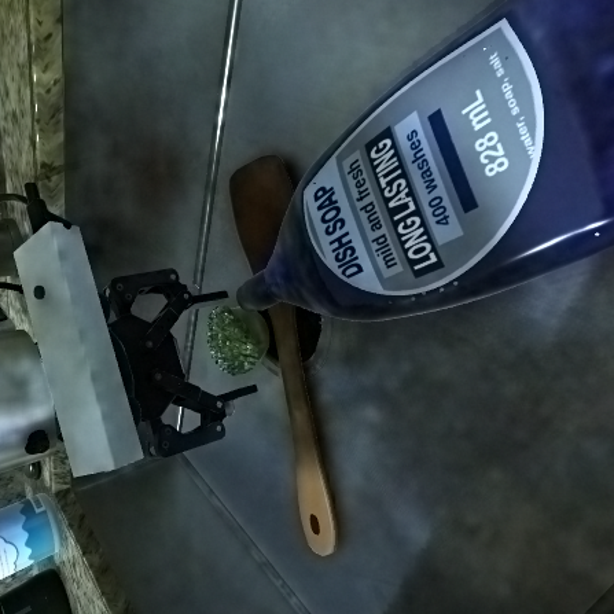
I want to know how far pixel (585, 503) is from the camera. Measure in mm. Digits only.

256

I want to know how far the dark blue soap bottle located at (528, 149) is from the camera. Measure in mm. Digits only.

194

I want to know how far the wooden cooking utensil located at (305, 445) is from the camera. Measure in mm. Digits only.

385

